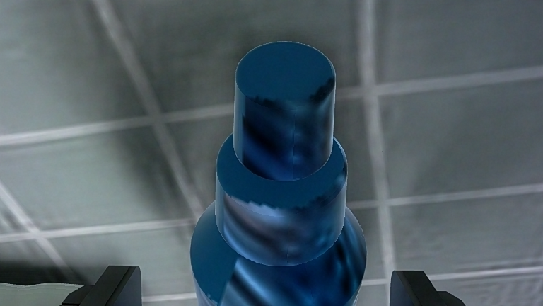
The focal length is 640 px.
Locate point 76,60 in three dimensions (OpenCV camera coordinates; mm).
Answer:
(-40, -19, 132)

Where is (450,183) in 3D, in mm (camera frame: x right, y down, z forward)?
(45, 7, 158)

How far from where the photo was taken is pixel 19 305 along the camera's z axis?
17.8 cm

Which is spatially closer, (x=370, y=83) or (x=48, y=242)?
(x=370, y=83)

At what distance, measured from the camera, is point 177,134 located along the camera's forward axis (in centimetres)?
14.8

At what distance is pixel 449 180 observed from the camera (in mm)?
158

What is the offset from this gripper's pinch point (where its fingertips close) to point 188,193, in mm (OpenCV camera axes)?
(-20, -27, 12)

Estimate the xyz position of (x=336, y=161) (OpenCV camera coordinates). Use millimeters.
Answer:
(13, 2, 126)

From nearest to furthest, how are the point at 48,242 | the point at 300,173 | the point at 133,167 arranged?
the point at 300,173 < the point at 133,167 < the point at 48,242

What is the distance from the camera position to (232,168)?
12.4cm

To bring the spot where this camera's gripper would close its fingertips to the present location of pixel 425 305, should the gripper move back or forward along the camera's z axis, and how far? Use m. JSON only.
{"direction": "back", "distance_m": 0.023}

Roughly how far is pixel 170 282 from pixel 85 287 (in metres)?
0.054

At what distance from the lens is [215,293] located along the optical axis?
0.451 feet

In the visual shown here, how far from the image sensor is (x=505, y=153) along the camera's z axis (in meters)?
0.150

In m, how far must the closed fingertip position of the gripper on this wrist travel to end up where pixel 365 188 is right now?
0.039

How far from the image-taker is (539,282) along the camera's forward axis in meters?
0.192

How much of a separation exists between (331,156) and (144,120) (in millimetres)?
45

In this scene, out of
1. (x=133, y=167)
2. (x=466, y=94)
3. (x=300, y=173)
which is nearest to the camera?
(x=300, y=173)

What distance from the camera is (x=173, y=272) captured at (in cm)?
19.3

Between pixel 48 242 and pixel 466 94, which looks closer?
pixel 466 94

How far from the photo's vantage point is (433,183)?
0.520ft

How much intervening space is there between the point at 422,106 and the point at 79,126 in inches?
3.06

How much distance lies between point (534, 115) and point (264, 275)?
6.9cm

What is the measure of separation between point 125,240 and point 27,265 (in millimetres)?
36

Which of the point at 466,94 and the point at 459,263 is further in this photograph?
the point at 459,263

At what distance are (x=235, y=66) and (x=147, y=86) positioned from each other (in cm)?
2.0

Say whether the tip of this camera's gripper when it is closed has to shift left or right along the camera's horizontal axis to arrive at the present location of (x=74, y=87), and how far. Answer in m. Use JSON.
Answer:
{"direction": "left", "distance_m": 0.041}
